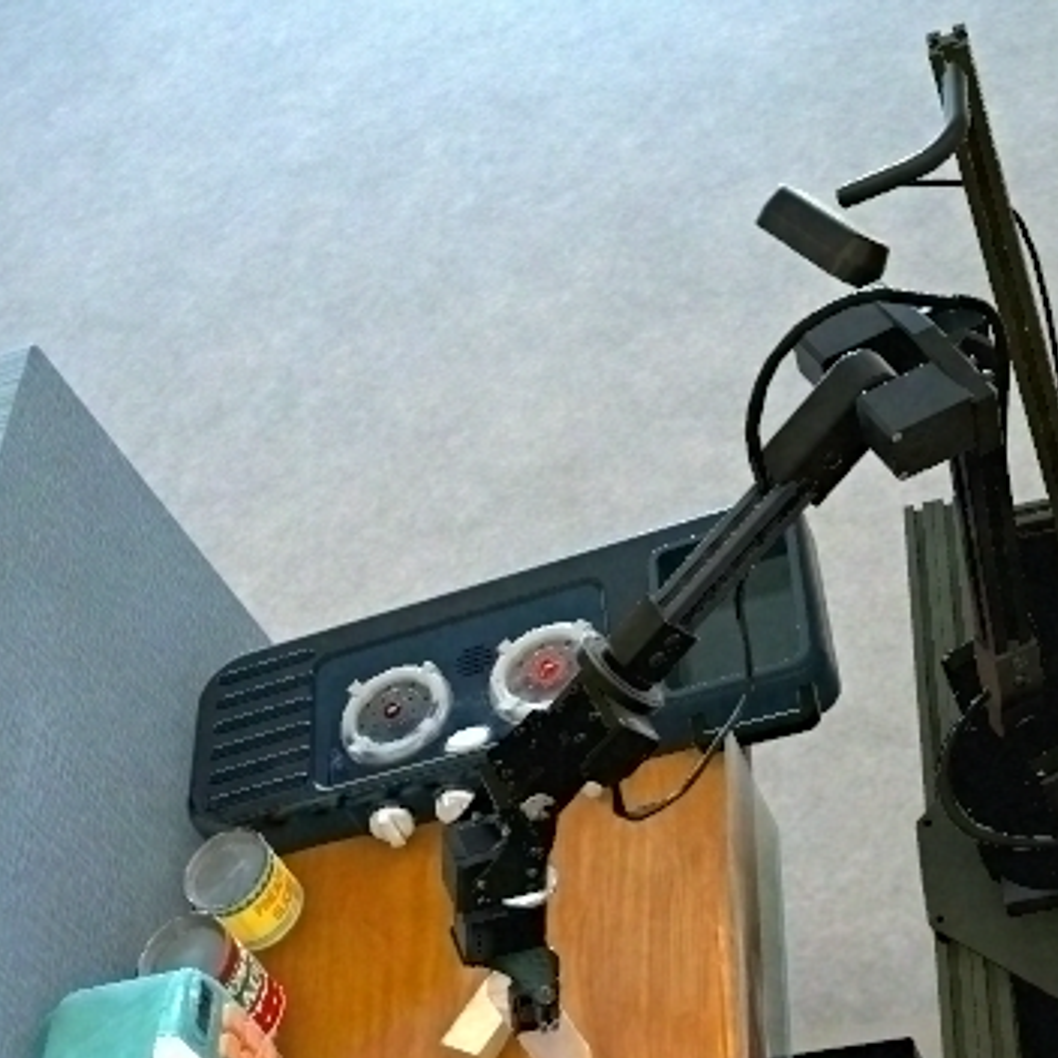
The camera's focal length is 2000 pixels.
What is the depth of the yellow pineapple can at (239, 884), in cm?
140.3
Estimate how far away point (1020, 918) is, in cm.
112.1
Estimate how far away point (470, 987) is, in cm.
128.1
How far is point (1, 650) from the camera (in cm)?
127.1
